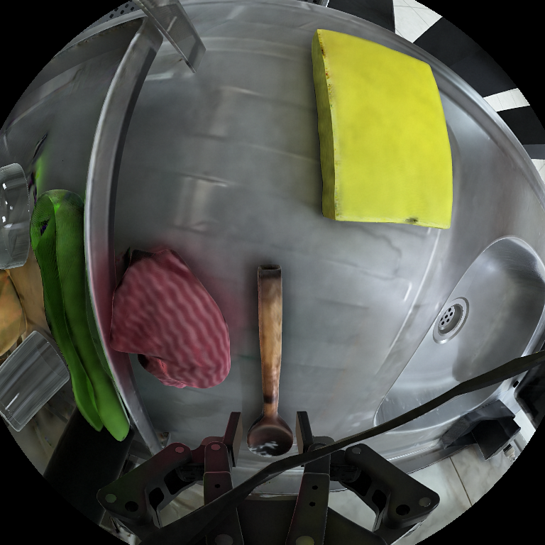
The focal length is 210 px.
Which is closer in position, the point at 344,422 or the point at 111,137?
the point at 111,137

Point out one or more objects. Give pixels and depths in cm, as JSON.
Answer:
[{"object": "black sponge caddy", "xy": [451, 430], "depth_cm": 24.4}, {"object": "clear glass", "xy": [52, 365], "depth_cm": 11.4}, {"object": "wooden spoon", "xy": [276, 439], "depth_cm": 19.4}, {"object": "pink striped cloth", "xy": [152, 329], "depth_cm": 10.3}]

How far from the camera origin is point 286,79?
0.091 m

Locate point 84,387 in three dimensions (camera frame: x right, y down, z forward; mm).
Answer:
(-169, 104, 117)

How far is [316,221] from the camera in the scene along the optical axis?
0.123 metres

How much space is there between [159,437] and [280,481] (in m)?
0.196

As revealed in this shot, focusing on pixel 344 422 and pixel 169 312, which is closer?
pixel 169 312

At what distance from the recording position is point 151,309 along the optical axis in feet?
0.335

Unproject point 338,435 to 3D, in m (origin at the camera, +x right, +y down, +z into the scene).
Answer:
(0.086, 0.210, 0.207)

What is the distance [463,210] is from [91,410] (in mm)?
367

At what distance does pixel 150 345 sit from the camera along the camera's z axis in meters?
0.102

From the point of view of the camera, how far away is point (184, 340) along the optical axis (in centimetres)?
10.6

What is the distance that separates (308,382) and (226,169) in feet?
0.581

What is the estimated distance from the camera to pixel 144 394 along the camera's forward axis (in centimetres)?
18.3

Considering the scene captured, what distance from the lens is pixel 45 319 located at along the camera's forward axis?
0.371 feet

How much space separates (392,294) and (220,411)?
7.87 inches

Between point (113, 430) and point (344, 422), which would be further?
point (344, 422)

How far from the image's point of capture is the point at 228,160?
0.362 ft
